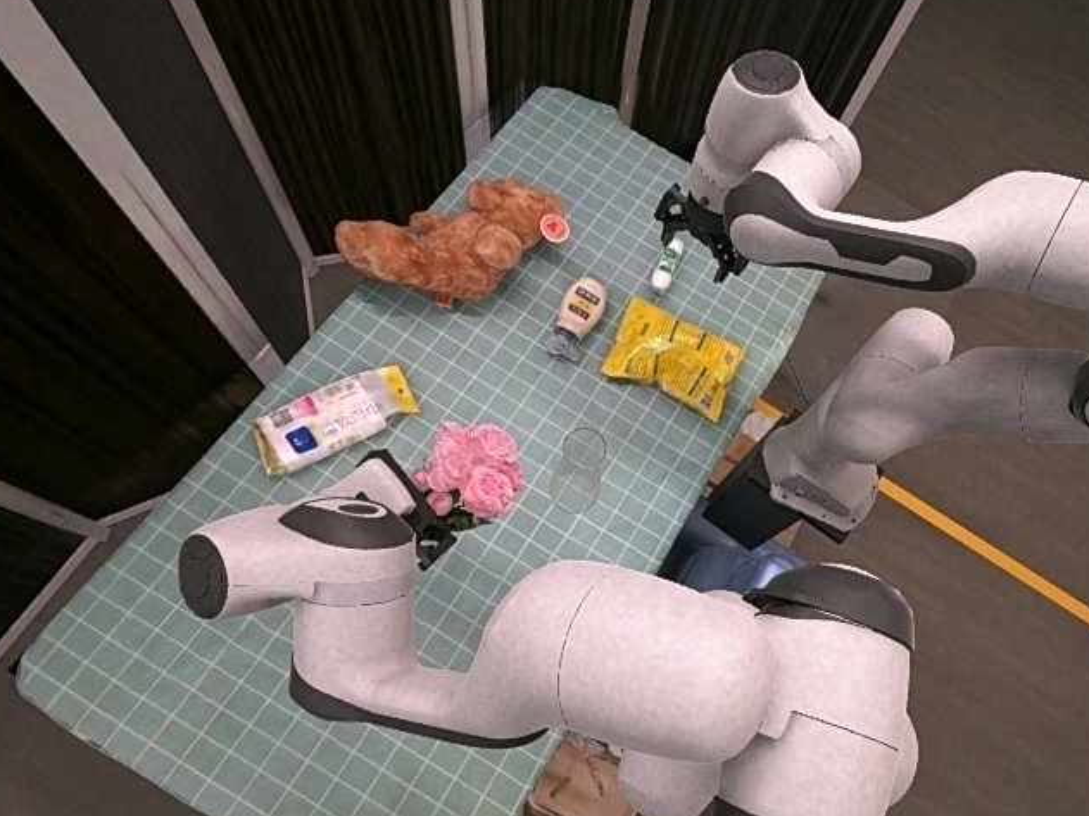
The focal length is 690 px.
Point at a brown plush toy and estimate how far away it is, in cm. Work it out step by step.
Location: (465, 264)
Edges: (366, 275), (564, 214)
Span in pixels = sqrt((564 - 366)^2 + (275 - 214)^2) = 207 px
Actual span ≈ 36.8 cm
Depth = focal length * actual span / span in pixels = 690 * 36.8 / 207 = 122.7 cm
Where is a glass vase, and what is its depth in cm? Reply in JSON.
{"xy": [570, 483], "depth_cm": 104.2}
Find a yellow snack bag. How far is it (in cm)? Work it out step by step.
Location: (661, 342)
Edges: (616, 333), (731, 384)
Span in pixels = sqrt((731 - 616)^2 + (384 - 333)^2) = 126 px
Actual span ≈ 23.5 cm
Depth = focal length * actual span / span in pixels = 690 * 23.5 / 126 = 128.7 cm
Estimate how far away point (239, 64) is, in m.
1.402
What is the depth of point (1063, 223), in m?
0.612
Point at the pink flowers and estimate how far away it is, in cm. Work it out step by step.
Location: (466, 461)
Edges: (433, 453), (513, 501)
Span in pixels = sqrt((513 - 433)^2 + (501 - 453)^2) = 93 px
Actual span ≈ 10.8 cm
Depth = focal length * actual span / span in pixels = 690 * 10.8 / 93 = 80.1 cm
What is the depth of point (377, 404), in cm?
115.1
